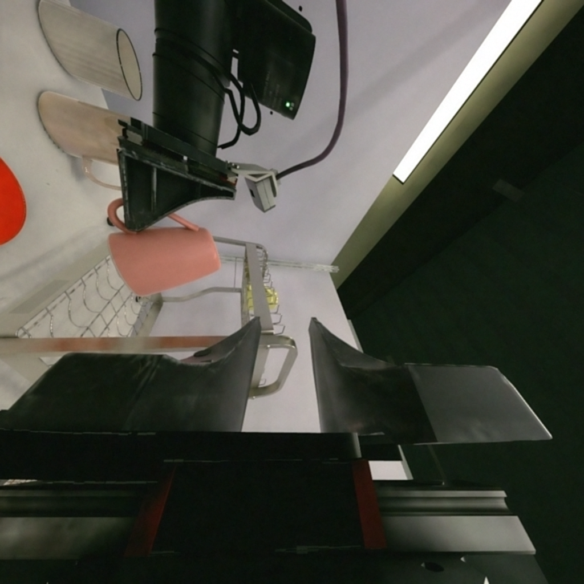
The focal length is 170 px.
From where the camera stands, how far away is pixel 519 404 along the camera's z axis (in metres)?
0.032

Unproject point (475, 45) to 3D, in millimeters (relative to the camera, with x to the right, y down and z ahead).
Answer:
(517, -692, 482)

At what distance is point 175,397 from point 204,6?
9.80 inches

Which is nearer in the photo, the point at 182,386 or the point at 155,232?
the point at 182,386

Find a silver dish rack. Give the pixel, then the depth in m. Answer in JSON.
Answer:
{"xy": [25, 363], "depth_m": 0.211}

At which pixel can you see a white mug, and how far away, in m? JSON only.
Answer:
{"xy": [109, 58], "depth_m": 0.297}

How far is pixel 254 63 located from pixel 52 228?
42.8 cm

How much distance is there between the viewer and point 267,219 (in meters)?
0.806

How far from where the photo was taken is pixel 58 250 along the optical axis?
0.314 metres

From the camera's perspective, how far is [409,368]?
3.5 cm

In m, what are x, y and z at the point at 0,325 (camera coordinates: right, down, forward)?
(-0.320, 0.037, 0.189)

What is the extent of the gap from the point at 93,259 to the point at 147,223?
222mm

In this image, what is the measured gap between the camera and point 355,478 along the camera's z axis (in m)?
0.024

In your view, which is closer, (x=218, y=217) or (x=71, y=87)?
(x=71, y=87)

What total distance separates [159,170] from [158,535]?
24.4 centimetres

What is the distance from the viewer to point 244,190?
27.12 inches

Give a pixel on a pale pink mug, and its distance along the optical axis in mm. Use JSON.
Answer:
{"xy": [84, 127], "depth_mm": 288}

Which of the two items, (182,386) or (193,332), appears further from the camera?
(193,332)

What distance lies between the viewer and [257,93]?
0.533 ft

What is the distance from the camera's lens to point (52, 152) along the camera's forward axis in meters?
0.296
